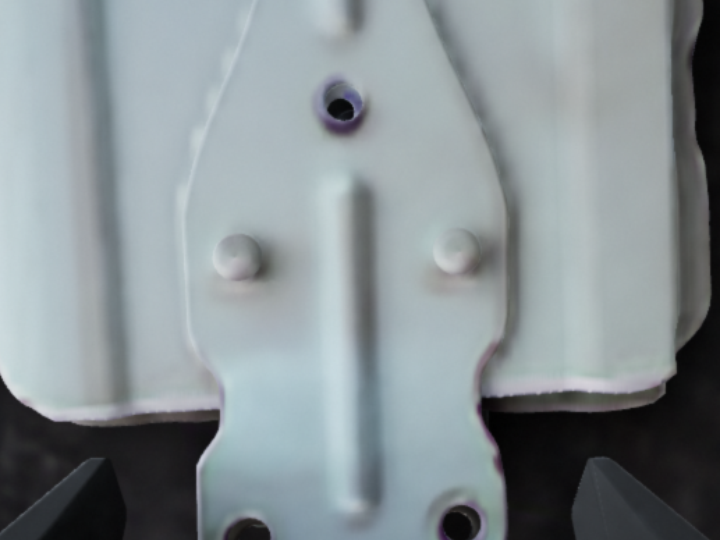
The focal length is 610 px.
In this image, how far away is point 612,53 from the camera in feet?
0.317

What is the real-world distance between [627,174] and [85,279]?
8.6 centimetres

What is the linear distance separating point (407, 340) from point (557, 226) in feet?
0.099

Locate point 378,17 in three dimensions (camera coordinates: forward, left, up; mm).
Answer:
(95, -3, 38)

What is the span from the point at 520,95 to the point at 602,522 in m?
0.065

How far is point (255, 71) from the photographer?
0.309ft

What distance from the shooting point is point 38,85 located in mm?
93

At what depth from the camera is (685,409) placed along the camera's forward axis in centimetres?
11.9

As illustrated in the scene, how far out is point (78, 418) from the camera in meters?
0.095

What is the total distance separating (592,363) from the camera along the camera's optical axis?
98mm

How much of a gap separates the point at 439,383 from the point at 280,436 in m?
0.026

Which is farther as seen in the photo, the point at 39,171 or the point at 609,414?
the point at 609,414

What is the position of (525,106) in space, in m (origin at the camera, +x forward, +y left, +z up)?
(0.098, -0.026, 0.026)

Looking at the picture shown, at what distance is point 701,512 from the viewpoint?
120 millimetres

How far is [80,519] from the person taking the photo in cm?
7.9

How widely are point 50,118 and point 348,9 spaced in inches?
1.90

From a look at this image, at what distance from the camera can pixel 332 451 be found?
9.5 cm

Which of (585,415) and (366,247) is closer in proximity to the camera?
(366,247)

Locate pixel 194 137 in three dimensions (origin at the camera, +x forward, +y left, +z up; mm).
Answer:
(96, 26, 21)

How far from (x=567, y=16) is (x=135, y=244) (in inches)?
3.00

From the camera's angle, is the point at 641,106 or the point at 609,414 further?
the point at 609,414
